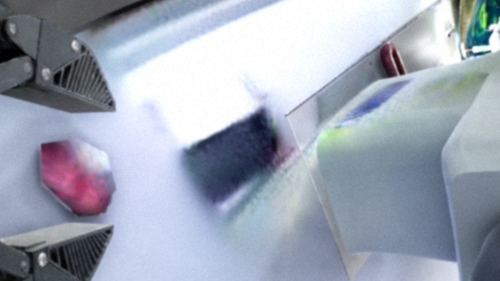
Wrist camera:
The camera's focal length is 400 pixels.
Input: What is the current distance between the fingertips and the white sewing machine located at x=398, y=146? Use cm.
Output: Estimated at 20.2 cm.
Input: If you want to line up with the red thread snips, is it a left or a right move?
Output: Going by the photo, right.
Input: Determine if the end effector, advanced 10 cm along its pointing direction, would still be short of the red thread snips.
Output: Yes
Input: How far left or right of the fingertips is pixel x=173, y=261? Use cm.
Output: Something like 2.7 cm right.
Input: 4 cm forward along the gripper axis — would that still leave it short of pixel x=184, y=38?
Output: Yes
Input: How far in front of the end effector tip, along its axis, is pixel x=173, y=261? Use cm.
Output: Around 4.8 cm to go.
Input: If the gripper were to line up with pixel x=184, y=38, would it shift left or right?
Output: Right.
Input: How much do I need to move up or down, in my own frame, to center the gripper on the red thread snips? Use cm.
Output: 11.4 cm up.
